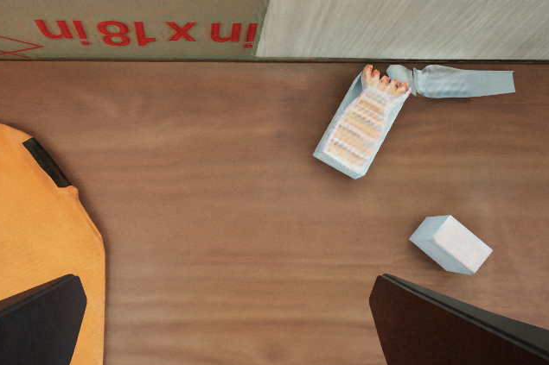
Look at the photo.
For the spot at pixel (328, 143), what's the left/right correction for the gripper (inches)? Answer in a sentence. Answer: Laterally, the spot at pixel (328, 143) lies away from the gripper tips by 2.8 in to the right.
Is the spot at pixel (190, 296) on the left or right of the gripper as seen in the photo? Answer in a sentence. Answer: To center on the spot at pixel (190, 296), the arm must translate left.
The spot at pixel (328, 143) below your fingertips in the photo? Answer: No.
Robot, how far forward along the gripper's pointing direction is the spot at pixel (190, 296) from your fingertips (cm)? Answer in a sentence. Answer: The spot at pixel (190, 296) lies ahead of the gripper tips, along the gripper axis, by 11.7 cm.
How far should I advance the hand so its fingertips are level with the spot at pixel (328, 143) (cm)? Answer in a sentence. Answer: The fingertips would come level with the spot at pixel (328, 143) after a forward move of 17.7 cm.
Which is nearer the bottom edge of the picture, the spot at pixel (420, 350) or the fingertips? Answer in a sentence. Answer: The spot at pixel (420, 350) is closer to the bottom edge than the fingertips.
